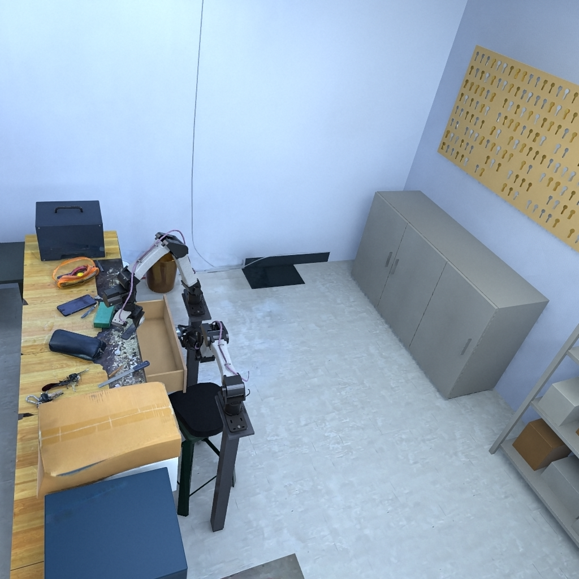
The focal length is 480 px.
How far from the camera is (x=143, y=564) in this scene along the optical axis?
3.974ft

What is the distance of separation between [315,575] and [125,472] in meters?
1.376

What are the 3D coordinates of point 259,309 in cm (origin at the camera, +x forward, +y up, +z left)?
(387.5, -15.7, 24.0)

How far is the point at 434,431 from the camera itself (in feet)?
10.431

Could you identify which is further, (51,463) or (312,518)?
(312,518)

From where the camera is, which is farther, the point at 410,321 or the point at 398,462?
the point at 410,321

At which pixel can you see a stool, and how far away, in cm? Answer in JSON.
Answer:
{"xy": [185, 467], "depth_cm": 229.2}

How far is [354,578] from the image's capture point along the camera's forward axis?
236.7 cm

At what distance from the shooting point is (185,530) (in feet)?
7.916

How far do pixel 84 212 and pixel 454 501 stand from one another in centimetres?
263.0

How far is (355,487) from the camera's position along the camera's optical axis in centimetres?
276.1

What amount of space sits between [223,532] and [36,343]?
130.6 centimetres

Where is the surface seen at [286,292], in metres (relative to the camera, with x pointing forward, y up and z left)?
(4.107, -0.027, 0.027)

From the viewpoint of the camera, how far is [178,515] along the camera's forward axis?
2.465 m

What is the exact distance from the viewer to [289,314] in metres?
3.883

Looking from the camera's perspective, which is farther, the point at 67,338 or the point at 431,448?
the point at 431,448

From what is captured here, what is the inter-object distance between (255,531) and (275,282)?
7.101 feet

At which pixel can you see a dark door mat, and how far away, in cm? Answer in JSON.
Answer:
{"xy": [267, 275], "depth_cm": 425.0}

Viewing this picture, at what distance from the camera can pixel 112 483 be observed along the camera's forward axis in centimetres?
136.2

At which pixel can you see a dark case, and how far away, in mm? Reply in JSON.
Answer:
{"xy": [65, 234], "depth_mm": 2429}

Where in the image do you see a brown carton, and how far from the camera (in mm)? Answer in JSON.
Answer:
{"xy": [72, 440], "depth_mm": 1397}
